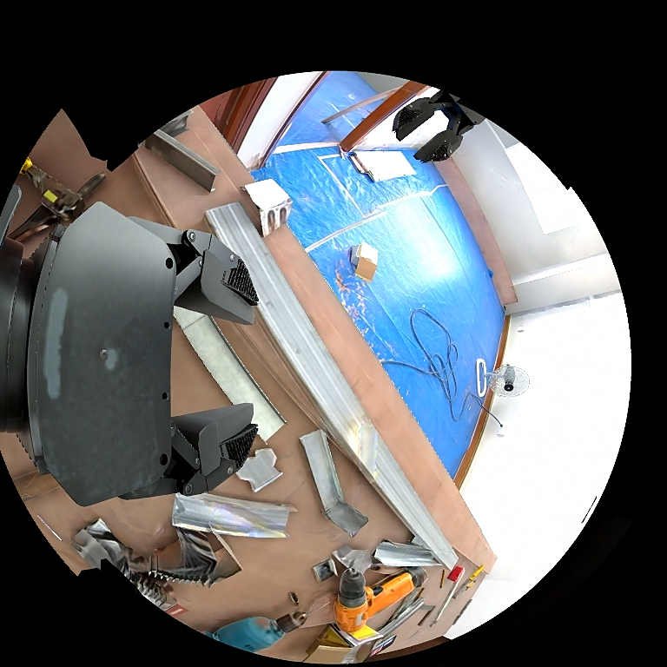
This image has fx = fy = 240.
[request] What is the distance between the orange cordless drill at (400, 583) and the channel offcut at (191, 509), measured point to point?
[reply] 430 mm
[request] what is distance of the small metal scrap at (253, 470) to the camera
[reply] 242 mm
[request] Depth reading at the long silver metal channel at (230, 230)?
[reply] 240 mm
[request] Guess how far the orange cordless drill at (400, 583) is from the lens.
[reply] 287 mm
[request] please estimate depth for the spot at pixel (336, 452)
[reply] 318 mm
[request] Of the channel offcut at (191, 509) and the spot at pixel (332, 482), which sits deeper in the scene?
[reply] The spot at pixel (332, 482)
